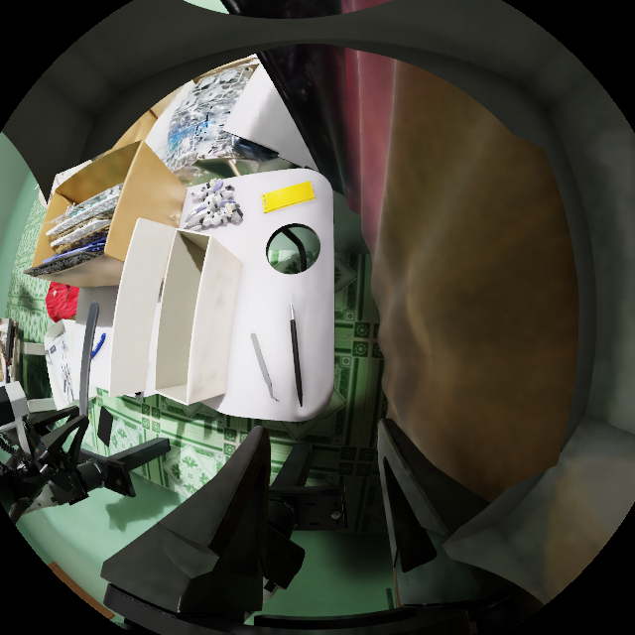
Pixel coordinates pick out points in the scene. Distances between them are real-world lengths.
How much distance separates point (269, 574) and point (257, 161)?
91.9 centimetres

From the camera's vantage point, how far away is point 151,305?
25.7cm

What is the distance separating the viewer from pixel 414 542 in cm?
6.1

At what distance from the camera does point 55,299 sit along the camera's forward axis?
28.23 inches

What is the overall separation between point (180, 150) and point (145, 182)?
40.1 centimetres

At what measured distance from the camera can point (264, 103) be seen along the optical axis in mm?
483

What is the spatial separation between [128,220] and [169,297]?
134 mm

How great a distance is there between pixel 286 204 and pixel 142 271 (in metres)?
0.239

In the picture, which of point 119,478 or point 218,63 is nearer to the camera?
point 218,63

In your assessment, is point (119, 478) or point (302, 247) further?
point (302, 247)

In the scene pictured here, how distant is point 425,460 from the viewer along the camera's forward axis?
0.063 meters

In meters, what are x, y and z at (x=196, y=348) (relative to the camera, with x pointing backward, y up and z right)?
(-0.266, -0.036, -0.138)

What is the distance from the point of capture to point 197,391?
0.885 ft

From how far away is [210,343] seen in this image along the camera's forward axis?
29.8 cm

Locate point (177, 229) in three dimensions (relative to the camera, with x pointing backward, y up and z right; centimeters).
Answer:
(-27.9, 11.4, -18.2)

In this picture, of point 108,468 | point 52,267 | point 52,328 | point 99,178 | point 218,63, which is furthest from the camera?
point 52,328

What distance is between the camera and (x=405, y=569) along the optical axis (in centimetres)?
5.4
